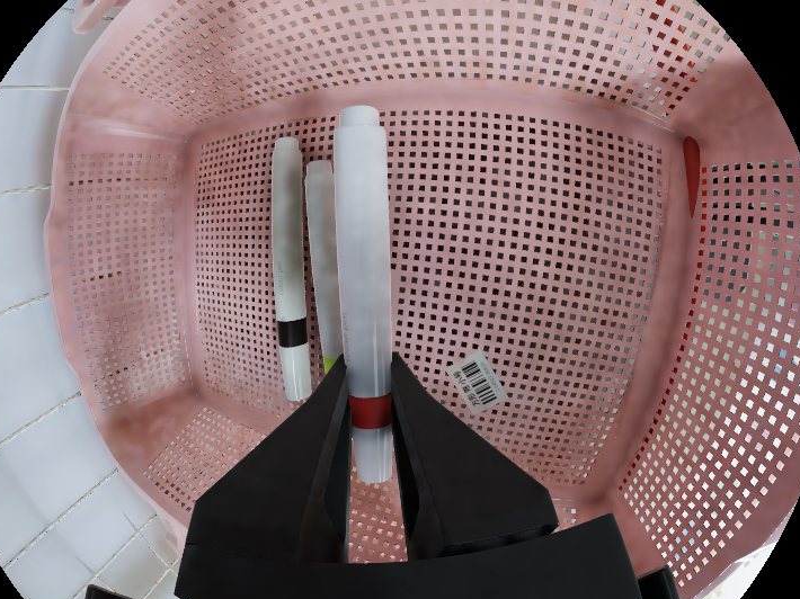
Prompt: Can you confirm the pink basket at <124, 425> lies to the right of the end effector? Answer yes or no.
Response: no

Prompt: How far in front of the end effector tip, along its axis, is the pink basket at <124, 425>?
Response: 10 millimeters

